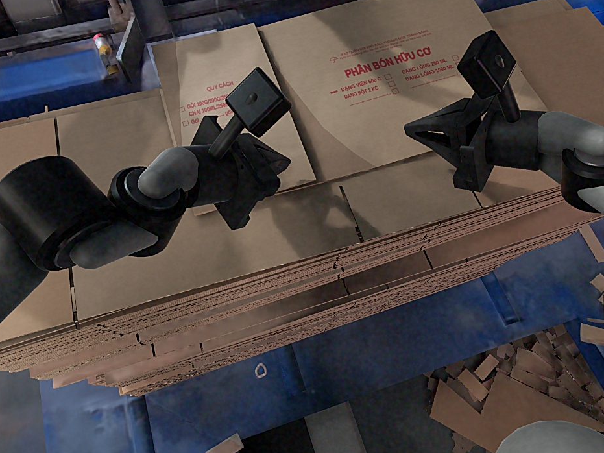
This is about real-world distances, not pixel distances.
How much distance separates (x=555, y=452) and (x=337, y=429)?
1.035 m

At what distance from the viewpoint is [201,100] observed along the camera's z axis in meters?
0.551

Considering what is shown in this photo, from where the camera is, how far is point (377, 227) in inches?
19.65

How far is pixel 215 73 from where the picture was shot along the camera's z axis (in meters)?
0.569

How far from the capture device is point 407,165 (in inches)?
21.09

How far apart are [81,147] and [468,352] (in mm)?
1004

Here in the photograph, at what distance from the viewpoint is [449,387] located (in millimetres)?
1385

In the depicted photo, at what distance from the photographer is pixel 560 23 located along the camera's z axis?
0.650 m

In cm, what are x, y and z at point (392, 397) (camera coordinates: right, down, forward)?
(29.3, 55.6, 138.4)

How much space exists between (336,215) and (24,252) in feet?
1.059

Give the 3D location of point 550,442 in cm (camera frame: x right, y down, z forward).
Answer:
(13.3, 11.5, 22.9)

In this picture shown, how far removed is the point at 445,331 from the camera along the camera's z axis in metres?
1.118

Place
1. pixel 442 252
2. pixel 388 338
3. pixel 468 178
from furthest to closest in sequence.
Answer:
pixel 388 338, pixel 442 252, pixel 468 178

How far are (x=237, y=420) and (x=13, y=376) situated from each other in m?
0.852

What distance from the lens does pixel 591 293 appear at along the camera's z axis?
1180 millimetres

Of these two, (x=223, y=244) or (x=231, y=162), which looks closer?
(x=231, y=162)

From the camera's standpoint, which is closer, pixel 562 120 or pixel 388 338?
pixel 562 120

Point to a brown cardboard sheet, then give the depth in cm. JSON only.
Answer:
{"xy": [547, 7], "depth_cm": 66.7}
